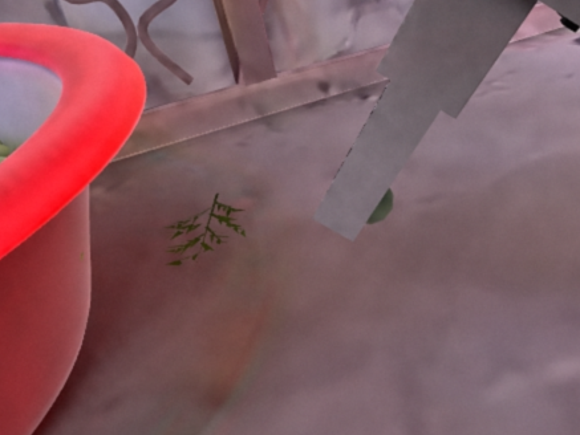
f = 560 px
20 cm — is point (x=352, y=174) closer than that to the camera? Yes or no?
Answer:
yes
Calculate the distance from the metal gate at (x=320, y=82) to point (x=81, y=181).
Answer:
36.8 cm
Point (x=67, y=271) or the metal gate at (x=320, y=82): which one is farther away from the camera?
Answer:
the metal gate at (x=320, y=82)
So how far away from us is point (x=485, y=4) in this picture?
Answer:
11.3 cm
